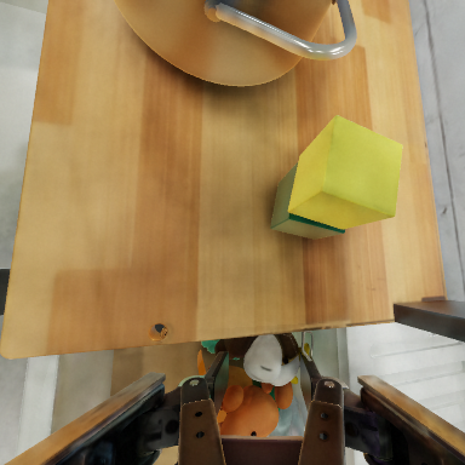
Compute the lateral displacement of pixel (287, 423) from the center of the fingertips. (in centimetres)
right by 1.9 cm
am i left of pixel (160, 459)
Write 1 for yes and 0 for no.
0
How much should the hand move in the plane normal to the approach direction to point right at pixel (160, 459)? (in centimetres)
left by 8.1 cm, down by 8.4 cm
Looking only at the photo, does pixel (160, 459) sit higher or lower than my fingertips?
lower
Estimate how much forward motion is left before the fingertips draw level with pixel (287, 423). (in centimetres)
3.9 cm
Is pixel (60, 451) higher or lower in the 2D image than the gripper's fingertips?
lower
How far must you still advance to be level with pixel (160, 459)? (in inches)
1.3 in
